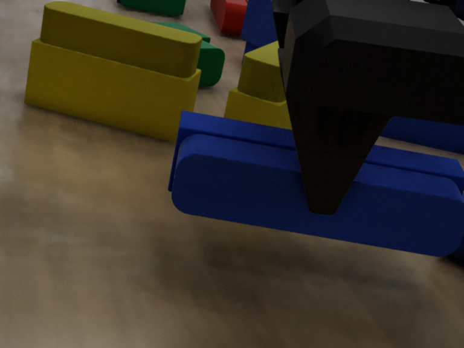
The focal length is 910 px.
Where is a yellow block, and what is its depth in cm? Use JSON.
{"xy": [125, 53], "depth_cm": 51.5}
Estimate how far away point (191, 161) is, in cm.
36.9
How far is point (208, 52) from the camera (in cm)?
63.1
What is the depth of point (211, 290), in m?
0.370
